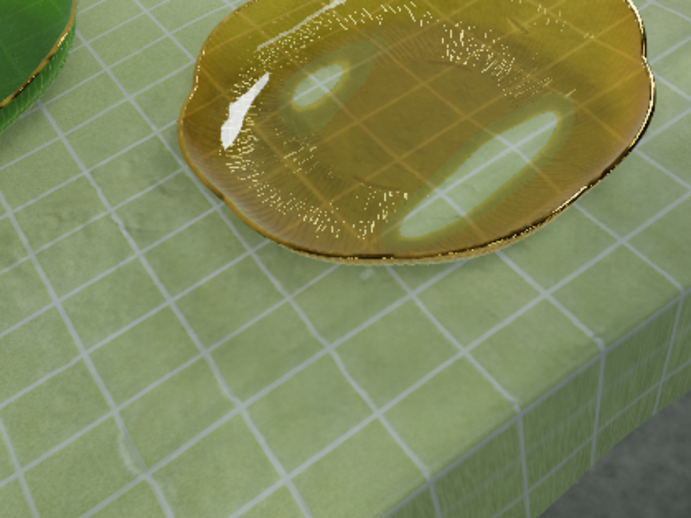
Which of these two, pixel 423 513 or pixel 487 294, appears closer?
pixel 423 513

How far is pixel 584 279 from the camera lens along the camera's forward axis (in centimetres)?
37.0

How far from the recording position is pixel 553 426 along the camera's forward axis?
1.209ft

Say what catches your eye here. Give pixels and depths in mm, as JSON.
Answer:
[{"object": "yellow plate", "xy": [526, 45], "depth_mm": 467}]

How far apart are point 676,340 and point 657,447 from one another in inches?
29.85

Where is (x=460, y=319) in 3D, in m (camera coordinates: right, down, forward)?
(0.053, 0.027, 0.370)

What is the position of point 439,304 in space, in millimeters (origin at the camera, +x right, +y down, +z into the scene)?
(44, 21, 377)

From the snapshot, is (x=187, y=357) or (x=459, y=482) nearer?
(x=459, y=482)

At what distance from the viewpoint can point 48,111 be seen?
512 millimetres

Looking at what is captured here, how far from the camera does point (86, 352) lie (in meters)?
0.39

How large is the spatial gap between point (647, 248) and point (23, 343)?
30.6cm

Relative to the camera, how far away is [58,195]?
1.520 ft

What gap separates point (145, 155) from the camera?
1.549 feet

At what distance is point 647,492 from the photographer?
1.05 m

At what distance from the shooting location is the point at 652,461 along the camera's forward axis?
1.07 metres

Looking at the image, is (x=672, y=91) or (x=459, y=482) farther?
(x=672, y=91)

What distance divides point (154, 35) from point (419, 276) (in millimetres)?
275

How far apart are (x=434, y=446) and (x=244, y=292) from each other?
12.5cm
